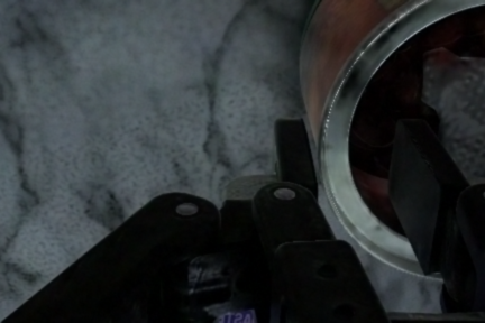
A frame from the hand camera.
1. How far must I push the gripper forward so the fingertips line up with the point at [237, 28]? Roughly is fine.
3 inches in the pointing direction.
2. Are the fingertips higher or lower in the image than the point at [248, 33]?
In the image, the fingertips appear lower than the point at [248, 33].
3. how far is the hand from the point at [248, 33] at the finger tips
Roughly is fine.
3 inches.
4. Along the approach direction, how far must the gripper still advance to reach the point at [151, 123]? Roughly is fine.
I'd say 3 inches.
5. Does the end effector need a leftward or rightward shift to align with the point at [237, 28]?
It's left for the point at [237, 28].
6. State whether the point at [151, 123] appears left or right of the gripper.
Easy: left.
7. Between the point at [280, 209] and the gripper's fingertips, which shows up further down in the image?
In the image, the point at [280, 209] appears further down.
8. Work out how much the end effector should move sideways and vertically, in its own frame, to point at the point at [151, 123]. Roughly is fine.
It's 2 inches to the left and 1 inch down in the gripper's frame.
